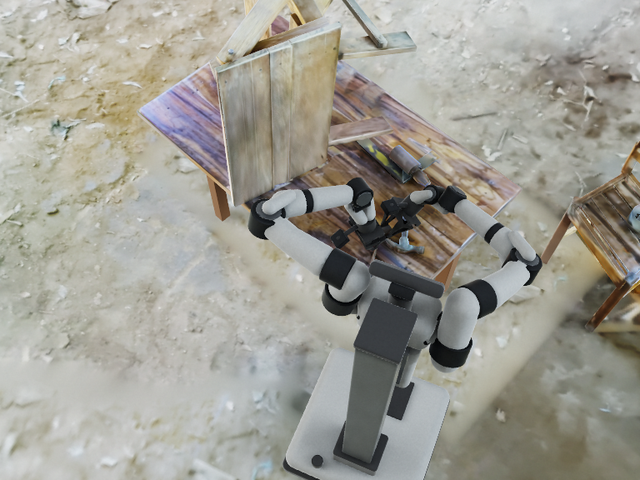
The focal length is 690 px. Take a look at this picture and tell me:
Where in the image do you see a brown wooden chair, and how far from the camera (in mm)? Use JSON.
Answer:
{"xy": [614, 228], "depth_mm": 2604}

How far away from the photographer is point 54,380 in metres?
2.738

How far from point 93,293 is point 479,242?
1.689 metres

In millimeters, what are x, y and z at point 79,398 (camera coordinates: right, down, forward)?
(-938, 619, 2701)

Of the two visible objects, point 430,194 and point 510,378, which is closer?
point 430,194

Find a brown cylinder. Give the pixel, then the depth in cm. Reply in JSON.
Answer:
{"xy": [406, 160], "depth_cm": 229.9}

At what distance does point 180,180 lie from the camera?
324.6cm

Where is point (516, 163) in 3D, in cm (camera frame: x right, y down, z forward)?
(93.7, -36.4, 330.5)

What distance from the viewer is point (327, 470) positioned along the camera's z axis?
237.9cm

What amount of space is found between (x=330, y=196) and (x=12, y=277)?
1810mm

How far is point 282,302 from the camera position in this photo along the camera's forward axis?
9.607ft

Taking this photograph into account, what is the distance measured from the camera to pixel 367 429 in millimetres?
1997

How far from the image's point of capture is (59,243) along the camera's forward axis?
3066 millimetres

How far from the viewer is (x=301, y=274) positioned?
9.825 feet

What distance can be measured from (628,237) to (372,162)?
1032mm

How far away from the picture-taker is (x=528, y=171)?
328.3cm

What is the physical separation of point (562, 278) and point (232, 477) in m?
1.601

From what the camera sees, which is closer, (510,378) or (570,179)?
(510,378)

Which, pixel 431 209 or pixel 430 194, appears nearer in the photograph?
pixel 430 194
